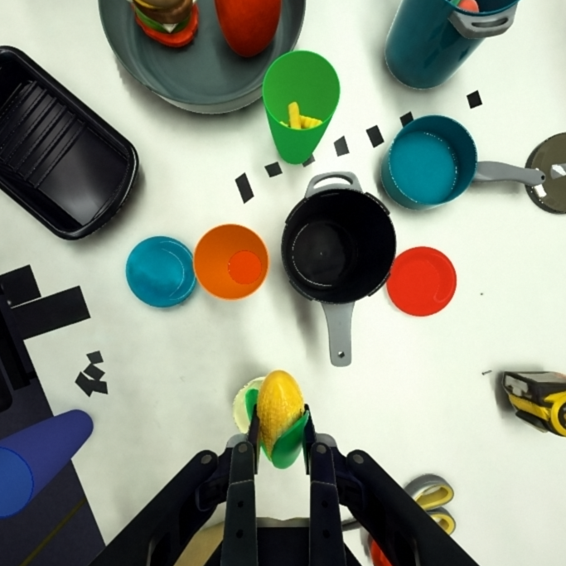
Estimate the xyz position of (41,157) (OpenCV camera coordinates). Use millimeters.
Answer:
(-340, -175, 263)

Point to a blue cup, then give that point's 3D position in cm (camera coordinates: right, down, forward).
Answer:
[11, 476], at (-33.0, 23.4, 21.8)

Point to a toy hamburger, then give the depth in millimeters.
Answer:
(165, 18), 233 millimeters

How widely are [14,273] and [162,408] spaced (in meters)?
0.29

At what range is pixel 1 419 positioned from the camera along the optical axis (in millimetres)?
1032

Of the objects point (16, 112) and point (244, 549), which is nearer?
point (244, 549)

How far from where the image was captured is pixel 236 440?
4.56 inches

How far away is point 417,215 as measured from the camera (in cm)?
27.7

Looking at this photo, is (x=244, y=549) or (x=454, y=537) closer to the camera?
(x=244, y=549)

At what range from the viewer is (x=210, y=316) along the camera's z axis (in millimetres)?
273

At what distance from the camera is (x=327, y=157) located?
0.27 metres

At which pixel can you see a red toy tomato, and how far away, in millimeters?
[249, 2], 208 millimeters

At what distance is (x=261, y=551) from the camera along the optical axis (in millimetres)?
65

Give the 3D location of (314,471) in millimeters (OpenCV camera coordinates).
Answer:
(15, 94, 93)

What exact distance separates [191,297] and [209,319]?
0.132 feet

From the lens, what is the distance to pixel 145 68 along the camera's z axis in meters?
0.26

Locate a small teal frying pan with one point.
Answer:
(444,154)

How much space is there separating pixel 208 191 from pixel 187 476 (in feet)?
0.97

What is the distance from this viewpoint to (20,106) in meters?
0.26

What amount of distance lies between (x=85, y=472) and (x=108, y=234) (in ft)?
1.17

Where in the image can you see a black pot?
(319, 257)

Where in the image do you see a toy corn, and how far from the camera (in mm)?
[279, 447], 120 mm
